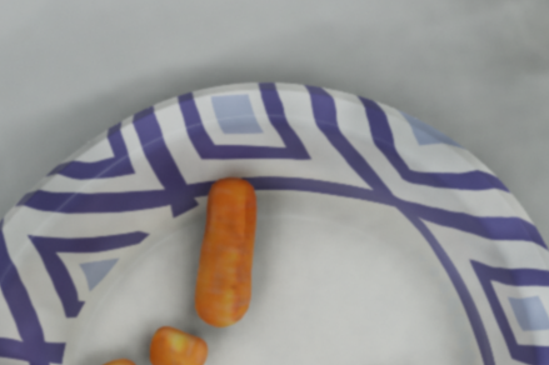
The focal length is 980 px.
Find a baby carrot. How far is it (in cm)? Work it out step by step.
Location: (229, 253)
Edge pixels: (220, 327), (231, 177)
Size in the image = √((231 - 220)² + (327 - 177)²) = 150 px
Actual size ≈ 3.9 cm
Depth = focal length · actual size / size in the image = 980 · 3.9 / 150 = 25.5 cm
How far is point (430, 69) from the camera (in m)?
0.279
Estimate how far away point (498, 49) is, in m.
0.280
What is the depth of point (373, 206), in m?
0.261
